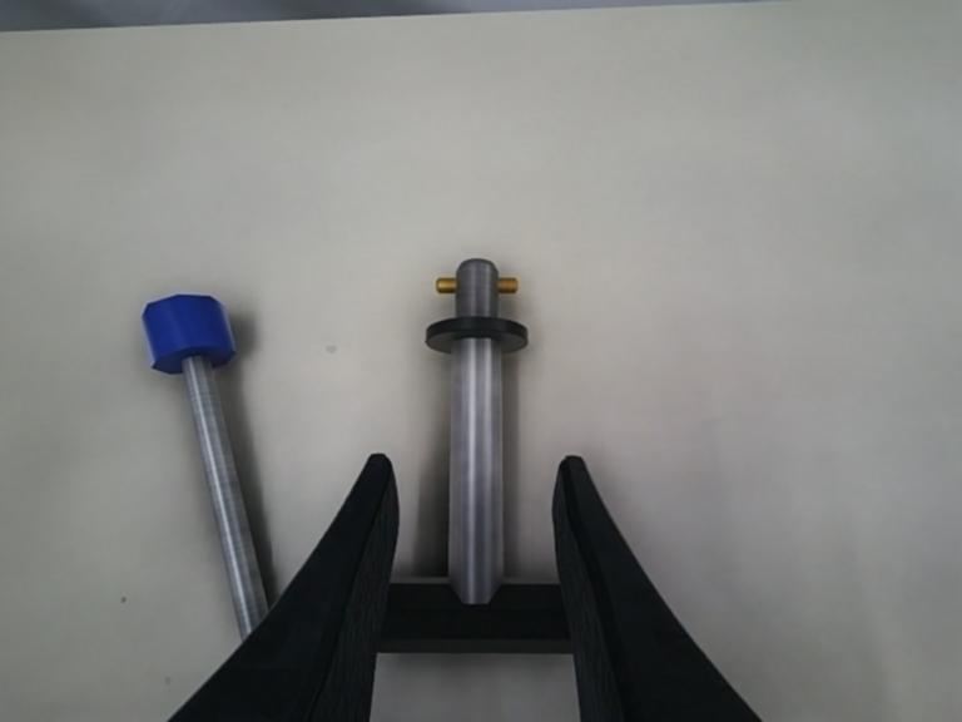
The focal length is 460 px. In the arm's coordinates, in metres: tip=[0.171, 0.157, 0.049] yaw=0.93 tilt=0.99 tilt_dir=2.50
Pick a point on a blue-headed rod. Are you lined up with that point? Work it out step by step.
Blue-headed rod: pixel (188, 335)
Spot straight below the gripper: (475, 482)
Error right in the picture ≈ -0.087 m
Error up in the picture ≈ 0.043 m
Picture right, in the arm's axes = (cos(yaw), sin(yaw)) = (cos(0.93), sin(0.93)) = (0.598, 0.802)
Picture up, in the arm's axes = (-sin(yaw), cos(yaw)) = (-0.802, 0.598)
Move = error right × picture right + error up × picture up = -0.087 × (0.598, 0.802) + 0.043 × (-0.802, 0.598) = (-0.087, -0.044) m
Target = tip + move = (0.171, 0.157) + (-0.087, -0.044) = (0.084, 0.113) m
Length of the move = √((-0.087)² + (-0.044)²) = 0.097 m
Lined up (within 0.02 m)? 0.097 ≥ 0.02, so no
